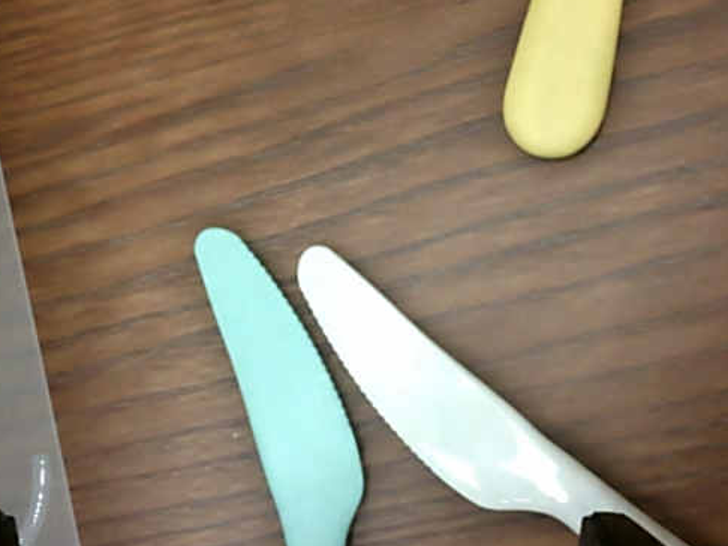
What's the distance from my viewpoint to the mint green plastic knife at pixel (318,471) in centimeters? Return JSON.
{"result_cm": 22.7}
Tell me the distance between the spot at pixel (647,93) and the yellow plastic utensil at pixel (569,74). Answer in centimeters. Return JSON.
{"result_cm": 1.9}
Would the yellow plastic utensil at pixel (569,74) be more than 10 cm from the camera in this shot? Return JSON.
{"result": true}
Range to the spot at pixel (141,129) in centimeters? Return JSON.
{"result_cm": 25.2}
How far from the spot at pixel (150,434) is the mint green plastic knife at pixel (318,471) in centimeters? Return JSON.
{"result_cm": 4.4}
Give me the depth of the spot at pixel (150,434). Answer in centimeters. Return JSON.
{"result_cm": 24.2}
